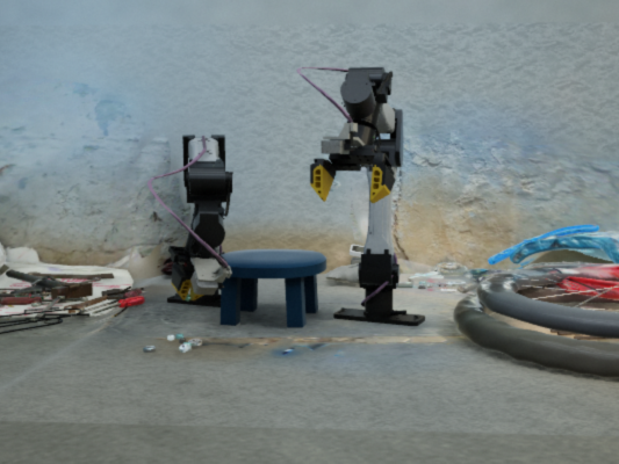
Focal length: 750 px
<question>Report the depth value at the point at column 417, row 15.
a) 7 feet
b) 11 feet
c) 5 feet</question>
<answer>a</answer>
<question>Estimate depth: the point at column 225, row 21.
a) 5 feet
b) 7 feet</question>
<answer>b</answer>
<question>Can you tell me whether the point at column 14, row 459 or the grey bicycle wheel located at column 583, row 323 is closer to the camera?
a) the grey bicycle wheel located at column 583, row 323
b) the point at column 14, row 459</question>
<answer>b</answer>
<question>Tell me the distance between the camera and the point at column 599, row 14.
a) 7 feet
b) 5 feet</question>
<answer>a</answer>
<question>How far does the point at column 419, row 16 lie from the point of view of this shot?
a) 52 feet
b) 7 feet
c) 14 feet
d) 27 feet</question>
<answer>b</answer>
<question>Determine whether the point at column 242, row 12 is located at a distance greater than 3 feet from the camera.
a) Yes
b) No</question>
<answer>a</answer>
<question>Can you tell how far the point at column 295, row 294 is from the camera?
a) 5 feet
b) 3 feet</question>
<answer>a</answer>
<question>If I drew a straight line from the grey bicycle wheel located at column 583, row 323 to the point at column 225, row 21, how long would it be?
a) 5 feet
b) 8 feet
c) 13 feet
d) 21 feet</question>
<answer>a</answer>
